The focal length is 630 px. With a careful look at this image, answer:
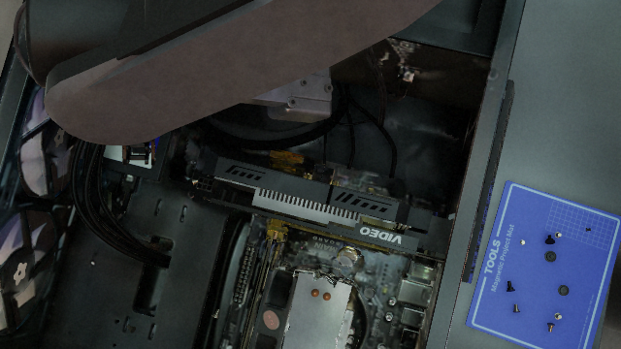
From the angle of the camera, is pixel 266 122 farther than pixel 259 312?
Yes

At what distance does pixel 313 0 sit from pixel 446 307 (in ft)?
0.818

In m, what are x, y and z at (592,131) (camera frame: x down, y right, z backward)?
(-0.041, 0.265, -0.595)

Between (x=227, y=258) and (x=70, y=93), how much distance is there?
0.364 metres

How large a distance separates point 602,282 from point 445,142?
7.50 inches

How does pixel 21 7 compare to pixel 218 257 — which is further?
pixel 218 257

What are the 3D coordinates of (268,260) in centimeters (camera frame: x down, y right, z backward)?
(7.8, -3.8, -57.6)

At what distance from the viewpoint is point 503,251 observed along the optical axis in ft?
1.930

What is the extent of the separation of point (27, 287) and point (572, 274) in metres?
0.490

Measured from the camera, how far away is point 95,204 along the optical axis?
0.609 metres

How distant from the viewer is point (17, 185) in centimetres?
49.7

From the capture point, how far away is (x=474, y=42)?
43.4 centimetres

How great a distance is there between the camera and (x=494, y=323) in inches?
22.91

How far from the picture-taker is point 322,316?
1.567ft

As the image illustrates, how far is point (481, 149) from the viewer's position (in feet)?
1.372

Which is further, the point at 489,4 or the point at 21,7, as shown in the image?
the point at 489,4

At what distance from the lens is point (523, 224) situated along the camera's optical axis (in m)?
0.589
